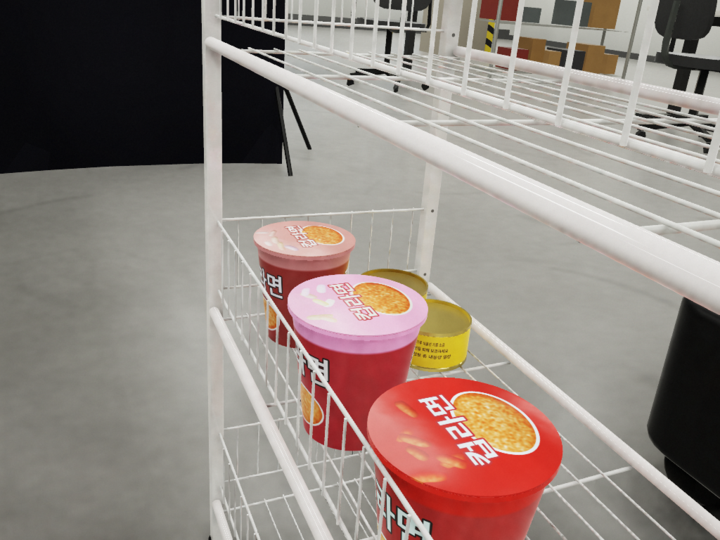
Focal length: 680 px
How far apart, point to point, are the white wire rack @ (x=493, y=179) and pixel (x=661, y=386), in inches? Somewhere around 33.6 in.
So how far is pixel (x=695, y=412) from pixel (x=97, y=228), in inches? I'd say 59.5 in.
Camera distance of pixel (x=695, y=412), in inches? The camera is 35.0 in from pixel (x=695, y=412).
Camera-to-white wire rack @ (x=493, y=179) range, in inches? About 8.4 in.
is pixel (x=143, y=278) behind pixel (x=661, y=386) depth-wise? yes
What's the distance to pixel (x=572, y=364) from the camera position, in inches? Its depth is about 52.6 in.
